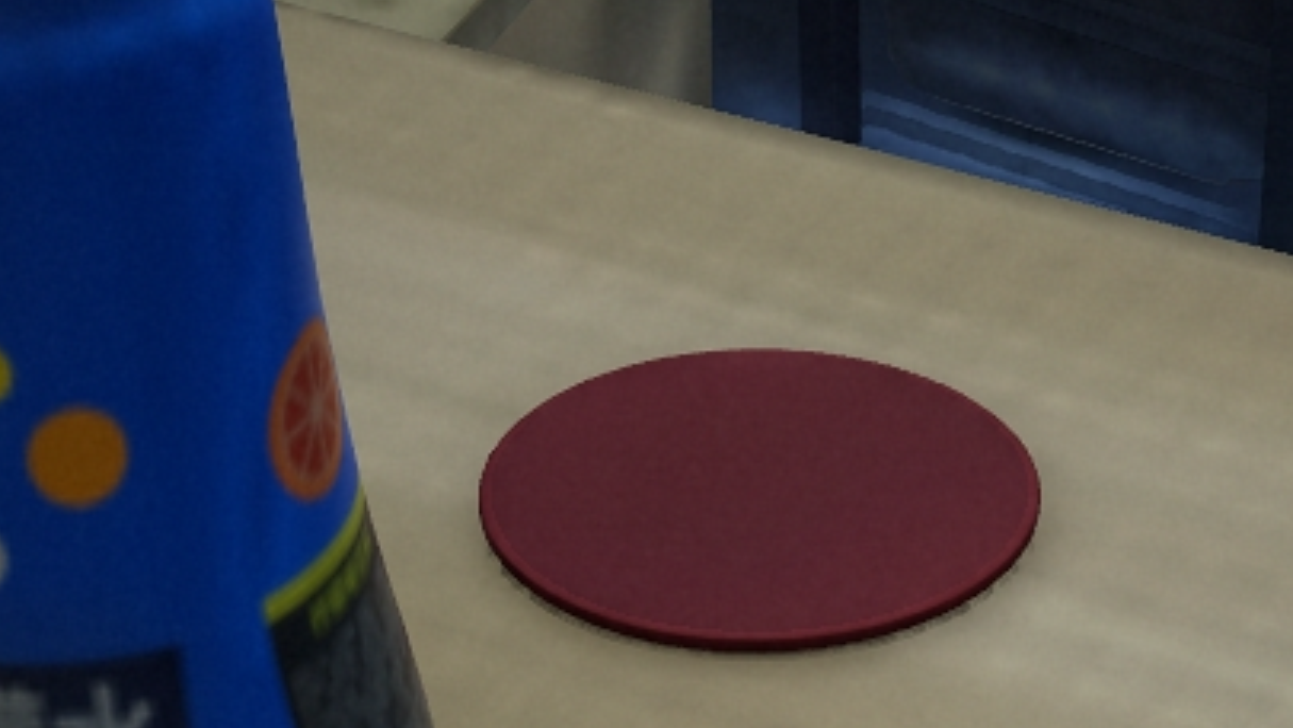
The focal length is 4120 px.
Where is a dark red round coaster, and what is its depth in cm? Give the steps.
Location: (678, 509)
Edges: (478, 499), (1039, 499)
Span in pixels = 1039 - 478 = 561 px
Physical span: about 9.0 cm
Distance from the camera = focal length * physical span / span in pixels = 4120 * 9.0 / 561 = 66.1 cm
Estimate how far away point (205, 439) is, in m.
0.395
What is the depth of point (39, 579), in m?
0.393
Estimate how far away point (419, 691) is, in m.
0.439
